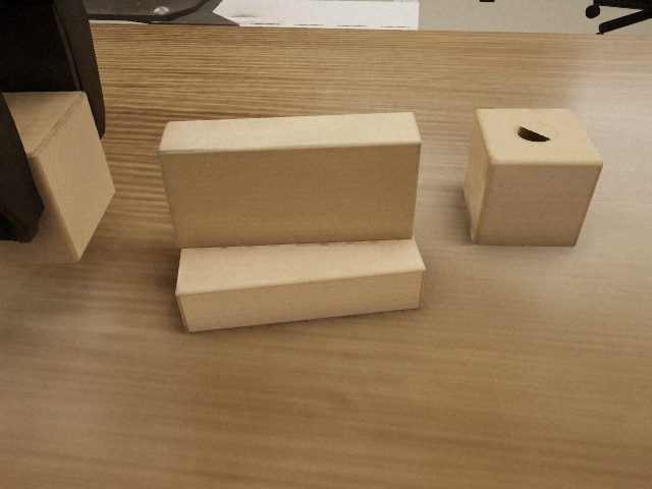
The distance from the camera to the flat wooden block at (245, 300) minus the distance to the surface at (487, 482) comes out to 2.6 cm.
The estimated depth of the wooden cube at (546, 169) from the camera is 14.5 cm.
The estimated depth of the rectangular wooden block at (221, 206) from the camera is 13.5 cm.
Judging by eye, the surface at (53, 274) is 15.9 cm from the camera.
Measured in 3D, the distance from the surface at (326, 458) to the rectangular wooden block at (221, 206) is 6.3 cm.
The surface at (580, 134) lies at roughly 15.4 cm from the camera.
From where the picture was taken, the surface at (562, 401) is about 12.2 cm away.
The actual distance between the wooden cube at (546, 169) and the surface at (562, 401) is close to 5.9 cm.
